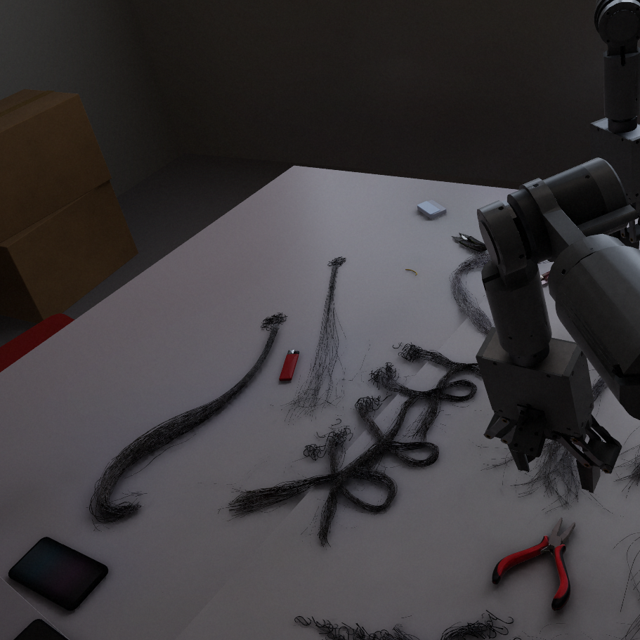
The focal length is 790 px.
For my depth test, please say which of point [561, 607] and the phone seen at [75, 582] is the farther object.
the phone seen at [75, 582]
For my depth test, please say which of point [152, 433] and point [130, 316] is the farther object.
point [130, 316]
For my depth test, please say which of point [471, 408] and point [418, 289] is the farther object.
point [418, 289]
For my depth test, please say which of point [42, 412] and point [196, 484] is the farther object.
point [42, 412]
Compute the norm of the vector from the phone seen at [75, 582] to point [152, 433]. Give it in cm.
approx. 27.1cm
